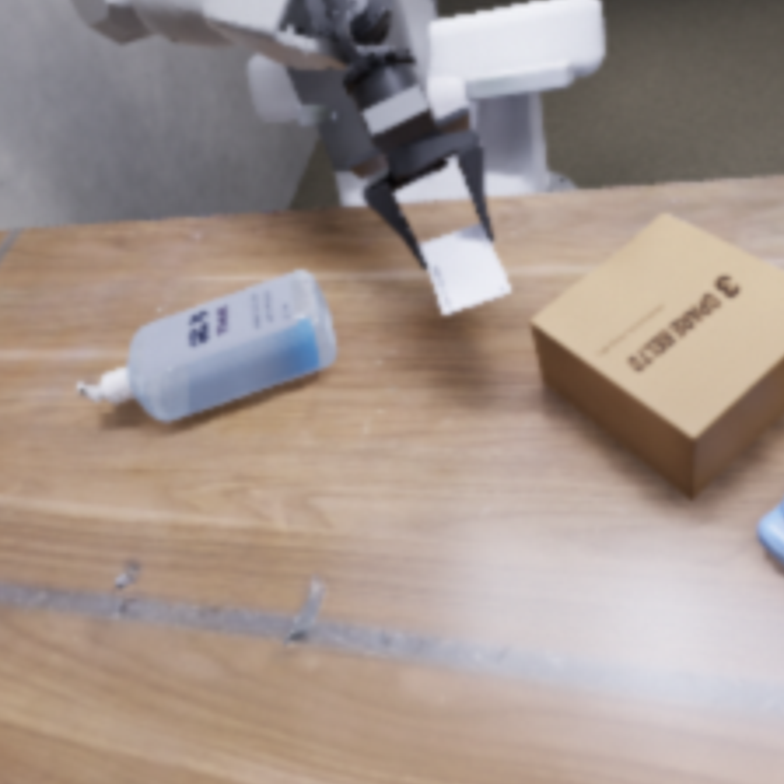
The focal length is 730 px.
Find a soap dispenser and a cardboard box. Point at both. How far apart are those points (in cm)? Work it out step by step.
Soap dispenser: pixel (201, 376), depth ≈ 66.2 cm
Cardboard box: pixel (659, 351), depth ≈ 50.9 cm
Gap across the image ≈ 35.8 cm
Depth gap = 66.2 - 50.9 = 15.3 cm
Distance = √(gap across the image² + depth gap²) = √(35.8² + 15.3²) = 38.9 cm
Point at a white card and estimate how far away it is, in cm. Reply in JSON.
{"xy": [456, 281], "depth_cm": 56.8}
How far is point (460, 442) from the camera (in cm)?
60.8
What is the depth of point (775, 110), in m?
2.006
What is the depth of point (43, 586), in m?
0.632
